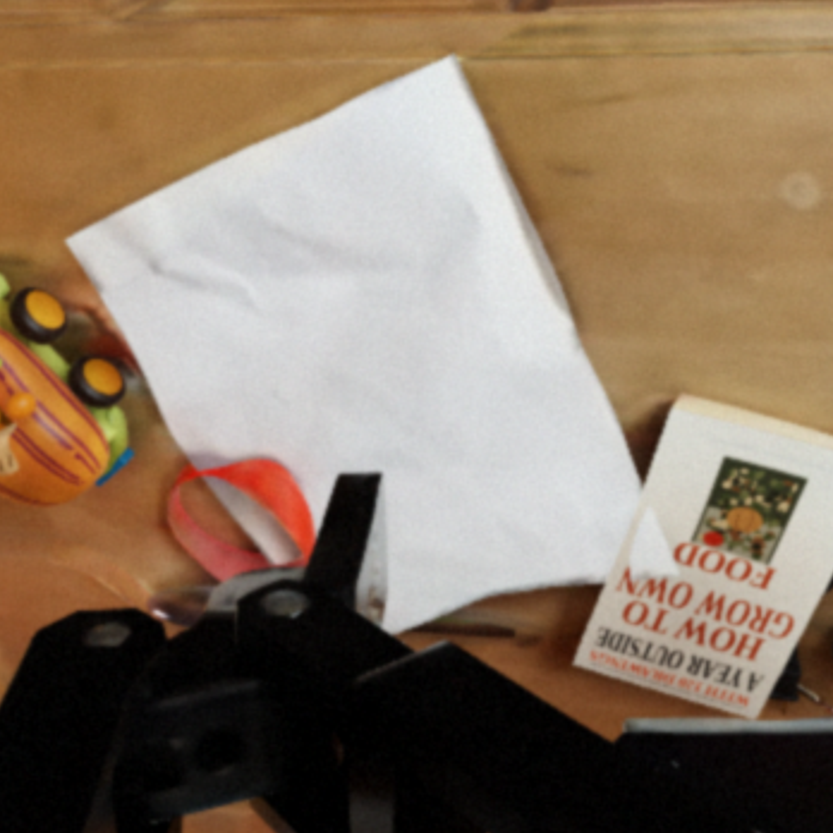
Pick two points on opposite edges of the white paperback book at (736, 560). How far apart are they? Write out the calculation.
Real size ≈ 10.5 cm
Opposite edges: (632, 520), (823, 594)
Size in the image = √((823 - 632)² + (594 - 520)²) = 205 px
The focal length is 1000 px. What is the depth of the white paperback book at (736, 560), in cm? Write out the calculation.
Depth = focal length × real size / size in the image = 1000 × 10.5 / 205 = 51.2 cm
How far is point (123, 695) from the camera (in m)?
0.097
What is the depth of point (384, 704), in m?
0.089
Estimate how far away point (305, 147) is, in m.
0.435
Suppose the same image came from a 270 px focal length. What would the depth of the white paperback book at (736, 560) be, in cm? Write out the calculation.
Depth = focal length × real size / size in the image = 270 × 10.5 / 205 = 13.8 cm
